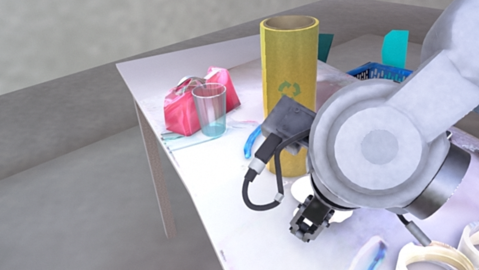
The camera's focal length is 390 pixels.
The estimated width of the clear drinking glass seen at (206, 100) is 6 cm.
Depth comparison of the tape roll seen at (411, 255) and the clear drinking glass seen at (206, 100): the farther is the clear drinking glass.
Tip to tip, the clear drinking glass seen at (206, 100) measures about 12 cm.
